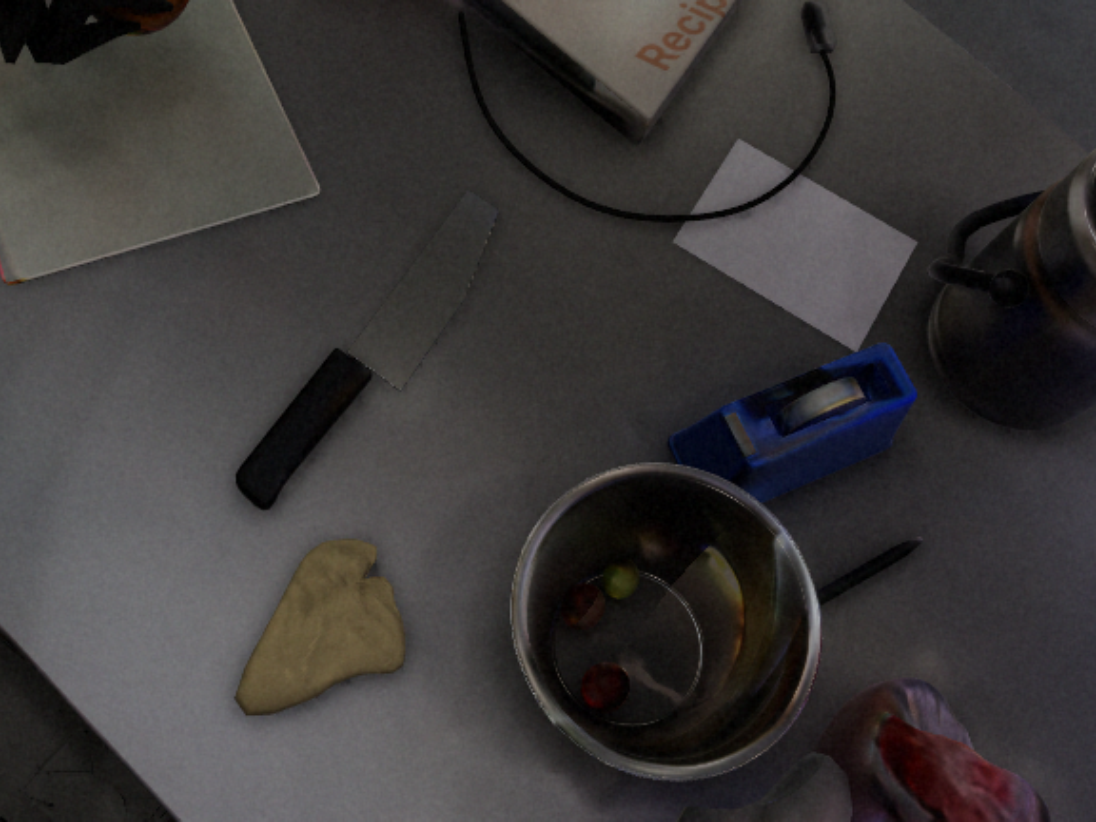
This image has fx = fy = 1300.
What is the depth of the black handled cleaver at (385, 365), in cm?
89.3
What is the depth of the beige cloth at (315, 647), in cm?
80.7
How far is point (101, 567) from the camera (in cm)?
80.2
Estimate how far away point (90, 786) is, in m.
1.28
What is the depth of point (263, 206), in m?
0.90
